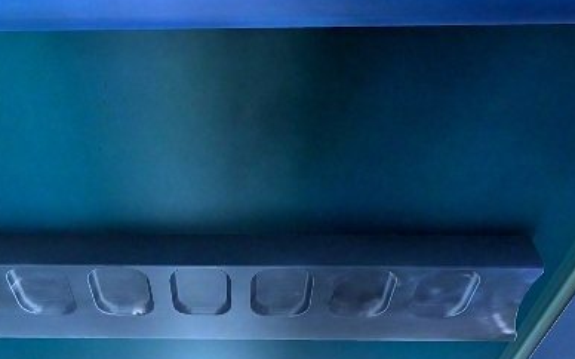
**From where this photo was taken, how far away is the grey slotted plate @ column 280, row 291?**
13.9 centimeters

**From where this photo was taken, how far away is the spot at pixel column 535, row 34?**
10.2 centimeters

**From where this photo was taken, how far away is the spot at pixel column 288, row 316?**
14.2 centimeters

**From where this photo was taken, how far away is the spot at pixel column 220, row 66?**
10.1 centimeters

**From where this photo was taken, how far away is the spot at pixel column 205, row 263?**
12.5 centimeters

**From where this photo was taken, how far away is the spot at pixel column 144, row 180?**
11.9 centimeters

